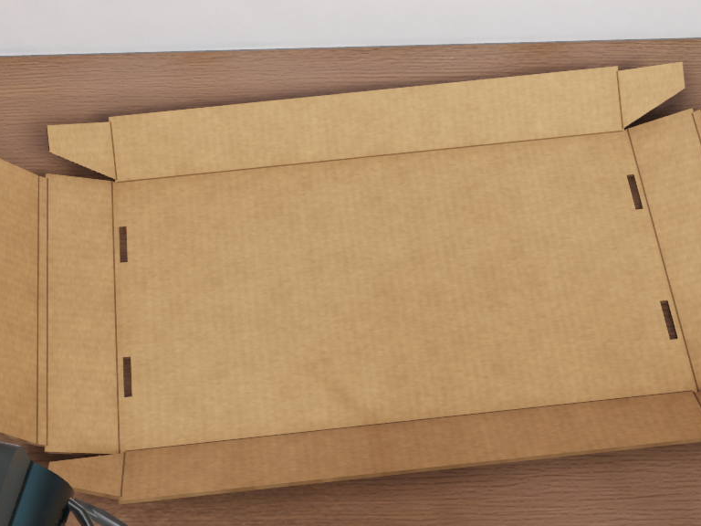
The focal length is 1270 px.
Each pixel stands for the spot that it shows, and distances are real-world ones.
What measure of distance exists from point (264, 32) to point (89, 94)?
0.120 m

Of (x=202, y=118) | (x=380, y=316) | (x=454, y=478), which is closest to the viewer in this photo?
(x=454, y=478)

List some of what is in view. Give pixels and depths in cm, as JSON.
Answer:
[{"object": "cardboard lid", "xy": [357, 359], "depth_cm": 72.3}]

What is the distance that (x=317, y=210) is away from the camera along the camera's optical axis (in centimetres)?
77.2

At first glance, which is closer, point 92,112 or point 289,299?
point 289,299

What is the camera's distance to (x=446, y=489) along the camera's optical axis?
68.9 cm

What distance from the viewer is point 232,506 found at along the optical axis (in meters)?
0.684

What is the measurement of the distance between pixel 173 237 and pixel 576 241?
241mm

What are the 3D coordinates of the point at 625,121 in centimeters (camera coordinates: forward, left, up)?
(79.8, -17.2, 8.8)

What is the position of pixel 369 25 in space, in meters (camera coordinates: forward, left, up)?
(0.818, -0.012, 0.153)

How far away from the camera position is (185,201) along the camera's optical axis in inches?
30.53

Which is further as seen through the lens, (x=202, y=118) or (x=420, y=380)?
(x=202, y=118)

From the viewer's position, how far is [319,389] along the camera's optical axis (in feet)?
2.343

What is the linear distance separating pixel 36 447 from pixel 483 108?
33.8 centimetres

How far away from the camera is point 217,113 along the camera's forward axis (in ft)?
2.576

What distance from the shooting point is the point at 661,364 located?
2.364 ft

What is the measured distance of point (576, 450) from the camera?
67.5 centimetres
